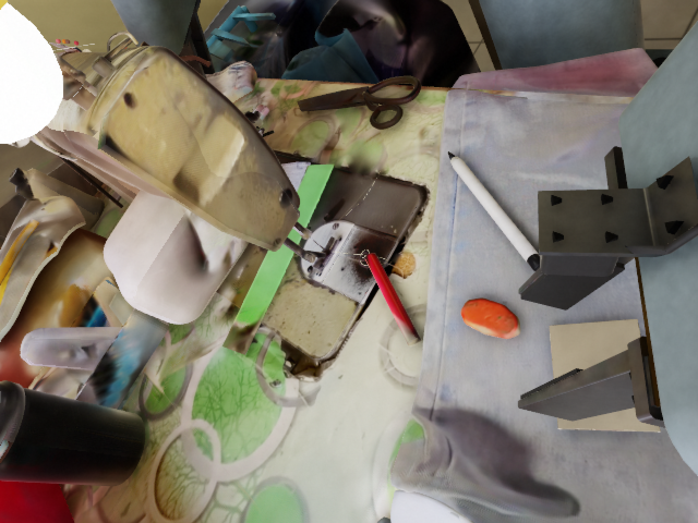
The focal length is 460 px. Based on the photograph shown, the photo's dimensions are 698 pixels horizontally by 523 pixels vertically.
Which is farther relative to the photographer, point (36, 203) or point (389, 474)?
point (36, 203)

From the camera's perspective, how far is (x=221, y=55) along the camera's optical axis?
814 millimetres

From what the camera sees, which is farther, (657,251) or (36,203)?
(36,203)

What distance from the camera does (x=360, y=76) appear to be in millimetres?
806

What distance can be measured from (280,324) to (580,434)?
0.258 meters

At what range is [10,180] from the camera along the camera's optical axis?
67.2cm

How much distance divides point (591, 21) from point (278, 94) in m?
0.380

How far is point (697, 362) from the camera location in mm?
122

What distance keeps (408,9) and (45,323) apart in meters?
0.791

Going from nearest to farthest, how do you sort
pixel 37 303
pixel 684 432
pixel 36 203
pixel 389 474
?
1. pixel 684 432
2. pixel 389 474
3. pixel 37 303
4. pixel 36 203

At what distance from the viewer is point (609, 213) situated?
155 millimetres

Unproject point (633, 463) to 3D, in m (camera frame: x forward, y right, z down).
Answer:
(0.235, 0.147, 0.104)

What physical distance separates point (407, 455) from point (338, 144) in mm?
332

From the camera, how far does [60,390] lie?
1.570 feet

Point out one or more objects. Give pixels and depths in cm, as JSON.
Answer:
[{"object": "white pen", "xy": [498, 213], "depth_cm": 33.5}, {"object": "dark brown scissors", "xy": [324, 102], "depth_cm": 52.9}, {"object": "sewing machine", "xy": [127, 111], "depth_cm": 25.2}, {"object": "black cylindrical container", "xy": [43, 436], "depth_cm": 37.1}]

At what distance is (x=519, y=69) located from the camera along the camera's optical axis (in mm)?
433

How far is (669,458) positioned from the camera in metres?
0.227

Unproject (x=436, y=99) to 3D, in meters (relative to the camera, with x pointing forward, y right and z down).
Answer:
(0.446, 0.086, -0.159)
